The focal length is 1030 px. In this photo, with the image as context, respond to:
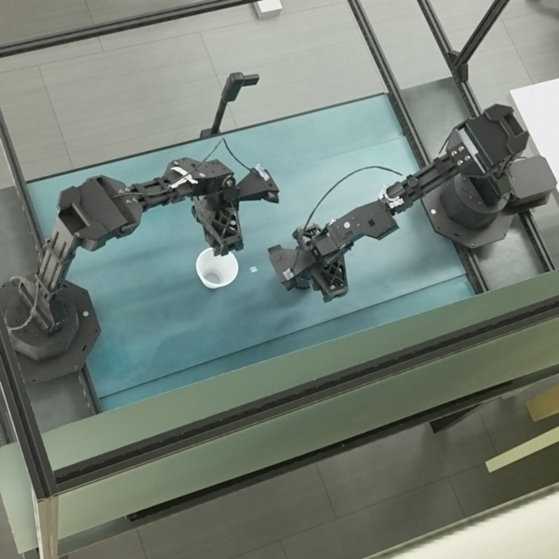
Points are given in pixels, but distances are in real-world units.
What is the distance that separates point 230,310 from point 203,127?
1.10 m

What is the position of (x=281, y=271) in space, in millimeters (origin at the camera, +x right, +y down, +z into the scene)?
(4, -15, 1863)

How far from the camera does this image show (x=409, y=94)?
2332 millimetres

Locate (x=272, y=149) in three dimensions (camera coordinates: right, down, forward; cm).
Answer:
(-1.6, -28.0, 220.4)

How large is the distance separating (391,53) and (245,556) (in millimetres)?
1620

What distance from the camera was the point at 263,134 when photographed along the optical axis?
2213mm

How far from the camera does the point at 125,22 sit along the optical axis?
2.22 metres

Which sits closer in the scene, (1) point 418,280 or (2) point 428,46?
(1) point 418,280

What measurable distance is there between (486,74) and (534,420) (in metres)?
1.13

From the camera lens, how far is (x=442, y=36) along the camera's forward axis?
2377 mm

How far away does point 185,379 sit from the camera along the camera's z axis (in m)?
1.99

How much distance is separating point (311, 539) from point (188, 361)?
2.886ft

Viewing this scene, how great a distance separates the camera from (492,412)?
2890mm

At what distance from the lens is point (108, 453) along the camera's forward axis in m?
0.91

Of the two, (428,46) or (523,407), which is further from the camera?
(428,46)

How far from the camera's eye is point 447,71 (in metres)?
3.27

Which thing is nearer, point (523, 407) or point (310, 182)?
point (310, 182)
